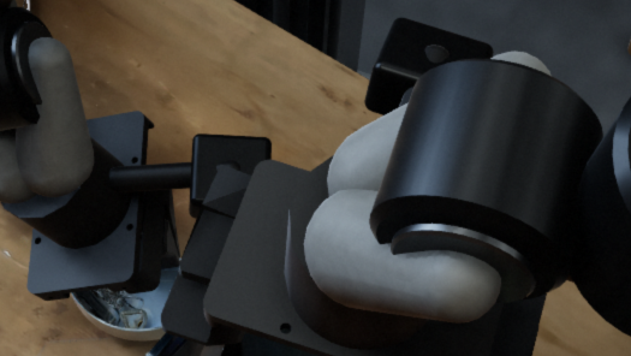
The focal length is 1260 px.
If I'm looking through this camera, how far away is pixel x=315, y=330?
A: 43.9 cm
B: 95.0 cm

A

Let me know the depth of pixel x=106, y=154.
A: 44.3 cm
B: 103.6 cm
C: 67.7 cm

C

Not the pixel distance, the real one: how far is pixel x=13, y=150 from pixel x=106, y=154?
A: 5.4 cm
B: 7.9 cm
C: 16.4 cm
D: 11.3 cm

A

